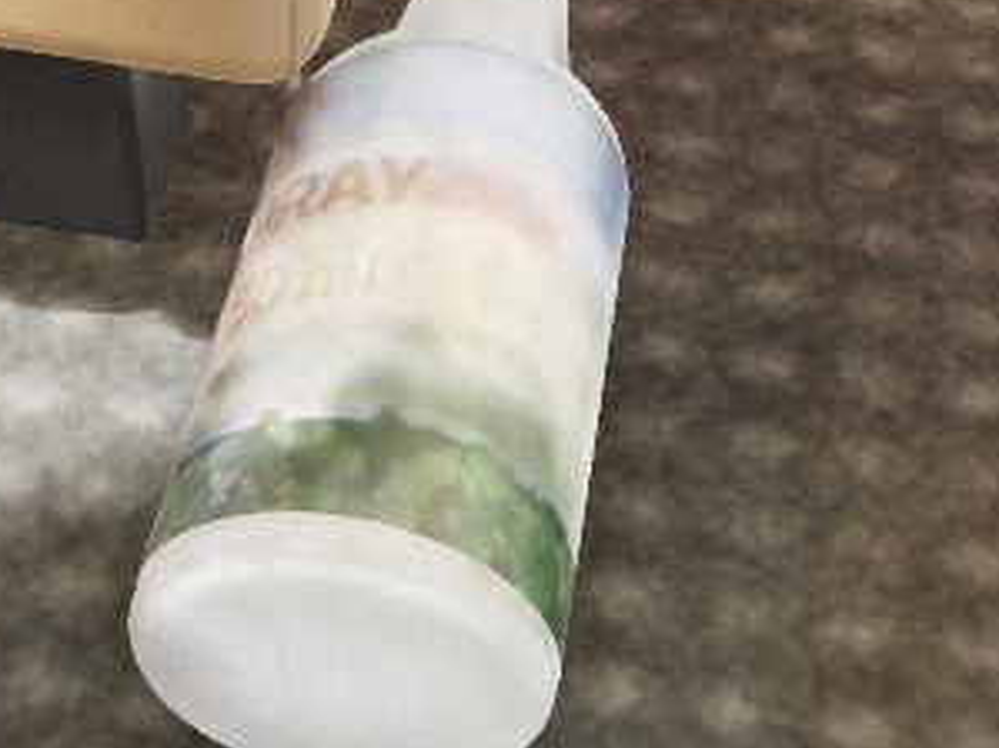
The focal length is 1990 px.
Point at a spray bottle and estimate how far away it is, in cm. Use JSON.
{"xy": [389, 482], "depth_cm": 36.6}
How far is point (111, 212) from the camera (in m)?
0.507
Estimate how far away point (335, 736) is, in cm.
40.1
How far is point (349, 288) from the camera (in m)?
0.398
